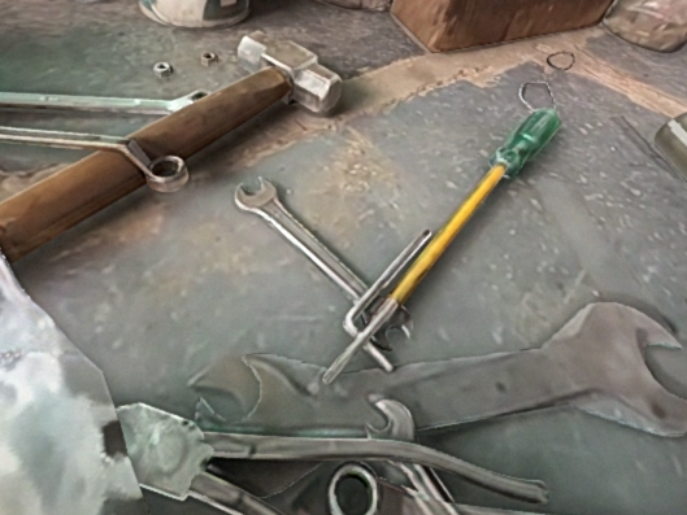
Report the depth value at the flat spanner at (483, 384). Report lengths in centimeters. Answer: About 21.1 cm
what is distance of point (466, 415) to the camera
Report lengths in centimeters. Answer: About 20.3 cm
Who's farther from the camera here, point (209, 143) or point (553, 118)? Answer: Point (553, 118)
How far from point (333, 104) is the flat spanner at (483, 384)? Report lengths in centimeters. Answer: About 21.6 cm
Tell me the distance between the camera and point (242, 511). Report lengths in centimeters. Answer: About 15.9 cm
